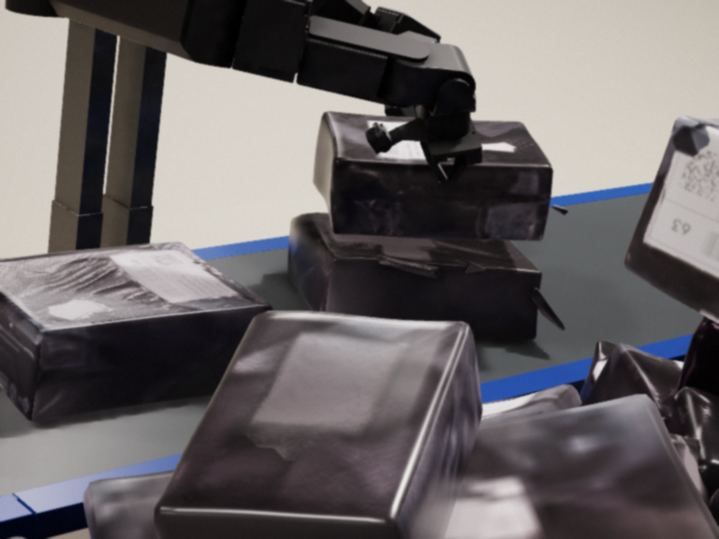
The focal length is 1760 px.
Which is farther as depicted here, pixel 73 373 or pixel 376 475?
pixel 73 373

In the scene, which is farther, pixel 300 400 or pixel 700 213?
pixel 700 213

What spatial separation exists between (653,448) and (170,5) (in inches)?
34.31

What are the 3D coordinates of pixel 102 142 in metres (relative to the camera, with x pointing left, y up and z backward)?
(0.389, 0.192, -2.671)

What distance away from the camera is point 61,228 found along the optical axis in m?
2.727

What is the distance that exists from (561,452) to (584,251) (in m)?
1.330

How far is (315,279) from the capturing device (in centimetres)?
241.7

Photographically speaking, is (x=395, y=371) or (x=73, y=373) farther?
(x=73, y=373)

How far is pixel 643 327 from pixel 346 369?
1.136 m

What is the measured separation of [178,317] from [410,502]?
75.1cm

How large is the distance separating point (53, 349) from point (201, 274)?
10.97 inches

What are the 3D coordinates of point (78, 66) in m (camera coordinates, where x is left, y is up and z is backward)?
(0.421, 0.303, -2.637)

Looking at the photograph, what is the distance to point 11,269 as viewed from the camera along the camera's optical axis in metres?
2.124

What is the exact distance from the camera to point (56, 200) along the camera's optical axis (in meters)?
2.731

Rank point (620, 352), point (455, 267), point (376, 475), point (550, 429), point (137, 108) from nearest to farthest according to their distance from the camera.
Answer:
point (376, 475) → point (550, 429) → point (620, 352) → point (455, 267) → point (137, 108)

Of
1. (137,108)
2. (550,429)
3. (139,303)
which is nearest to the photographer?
(550,429)

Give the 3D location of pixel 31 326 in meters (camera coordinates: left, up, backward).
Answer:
(0.370, -0.064, -1.987)

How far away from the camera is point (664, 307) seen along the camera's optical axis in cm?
268.5

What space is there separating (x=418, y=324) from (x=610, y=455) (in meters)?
0.208

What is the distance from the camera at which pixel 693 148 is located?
1.828 m

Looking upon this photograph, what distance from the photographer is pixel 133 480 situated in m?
1.601

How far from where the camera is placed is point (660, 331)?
258.4 centimetres

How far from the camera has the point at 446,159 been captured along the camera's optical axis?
2222 mm
